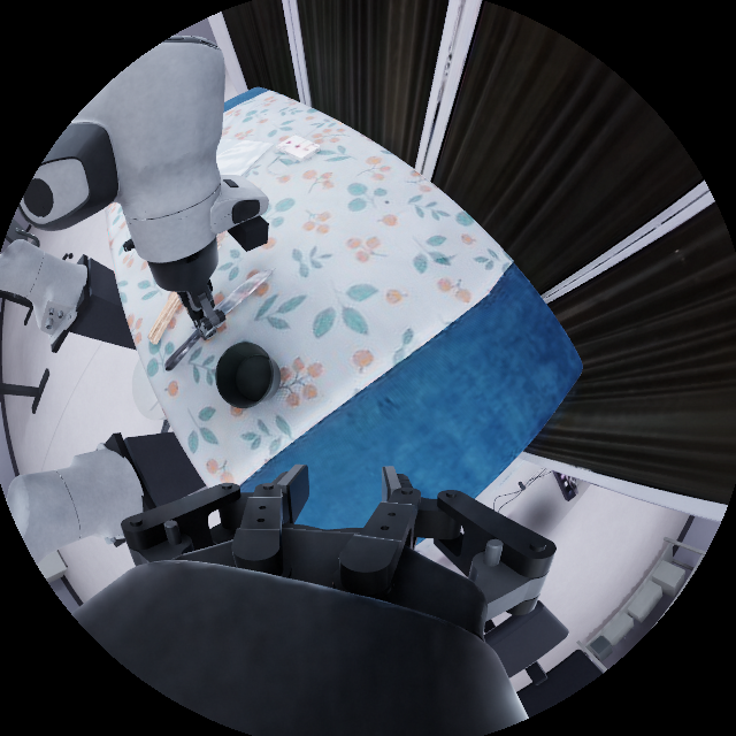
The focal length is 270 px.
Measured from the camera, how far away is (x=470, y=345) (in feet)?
1.12

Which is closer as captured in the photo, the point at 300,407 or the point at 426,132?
the point at 300,407

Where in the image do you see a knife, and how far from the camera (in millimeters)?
[252,284], 324 millimeters

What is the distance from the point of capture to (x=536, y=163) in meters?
0.40

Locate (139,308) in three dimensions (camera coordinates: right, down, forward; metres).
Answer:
(-0.412, -0.107, 0.347)

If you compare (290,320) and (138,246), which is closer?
(138,246)

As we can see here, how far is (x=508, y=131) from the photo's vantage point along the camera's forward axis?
361mm

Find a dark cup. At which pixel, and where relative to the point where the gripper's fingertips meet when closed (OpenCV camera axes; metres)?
(253, 369), offset (-0.136, -0.065, 0.184)

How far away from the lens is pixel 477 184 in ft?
1.85

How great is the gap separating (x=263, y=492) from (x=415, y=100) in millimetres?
795

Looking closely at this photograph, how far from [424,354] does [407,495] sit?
0.839 ft

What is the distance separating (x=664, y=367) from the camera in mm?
323

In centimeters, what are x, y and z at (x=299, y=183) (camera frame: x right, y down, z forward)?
(-11.9, -32.1, 37.4)

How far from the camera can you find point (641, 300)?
0.39 meters

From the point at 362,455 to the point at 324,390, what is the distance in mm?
96

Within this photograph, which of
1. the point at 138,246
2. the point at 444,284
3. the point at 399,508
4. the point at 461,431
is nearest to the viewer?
the point at 399,508

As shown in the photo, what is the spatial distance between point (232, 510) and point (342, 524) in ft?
0.88

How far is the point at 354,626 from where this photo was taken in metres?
0.02

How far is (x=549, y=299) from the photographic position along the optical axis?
79.3 centimetres
